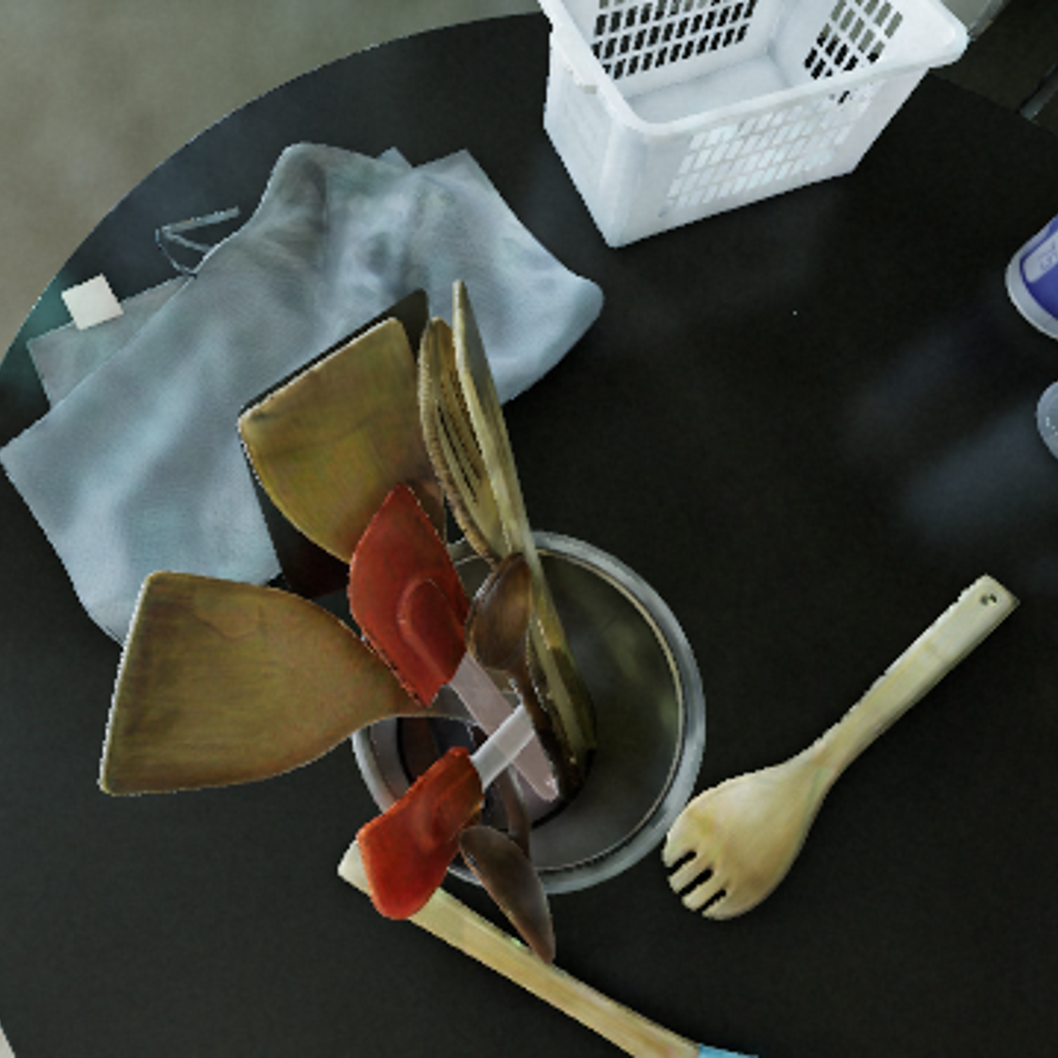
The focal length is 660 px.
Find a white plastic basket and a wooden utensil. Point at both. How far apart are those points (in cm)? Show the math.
White plastic basket: at (656, 157), depth ≈ 47.9 cm
Wooden utensil: at (236, 680), depth ≈ 20.6 cm
Offset across the image ≈ 38.3 cm
Depth offset = 47.9 - 20.6 = 27.3 cm
Distance = √(offset across the image² + depth offset²) = √(38.3² + 27.3²) = 47.0 cm
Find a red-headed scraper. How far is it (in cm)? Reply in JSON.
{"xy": [407, 874], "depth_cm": 21.9}
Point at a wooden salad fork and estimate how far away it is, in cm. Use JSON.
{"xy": [730, 844], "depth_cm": 38.7}
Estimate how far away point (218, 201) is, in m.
0.575
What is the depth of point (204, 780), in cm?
19.2
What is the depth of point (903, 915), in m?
0.386
